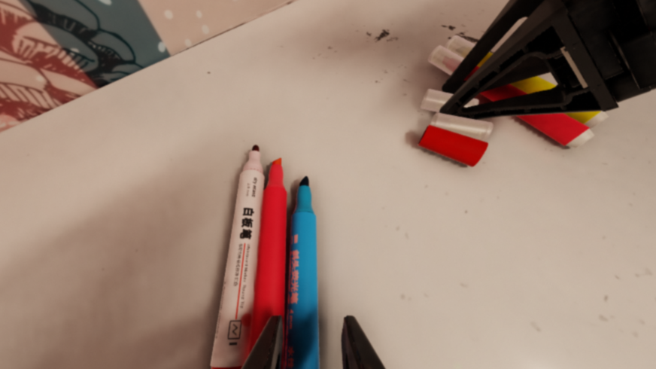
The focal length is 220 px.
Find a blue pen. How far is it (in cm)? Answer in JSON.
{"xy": [302, 272], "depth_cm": 11.0}
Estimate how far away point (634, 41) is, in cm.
8.8
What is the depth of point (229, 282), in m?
0.108
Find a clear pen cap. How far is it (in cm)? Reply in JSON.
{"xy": [433, 102], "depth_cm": 17.5}
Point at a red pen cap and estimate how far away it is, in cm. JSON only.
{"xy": [470, 150], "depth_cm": 14.6}
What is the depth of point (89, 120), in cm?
19.3
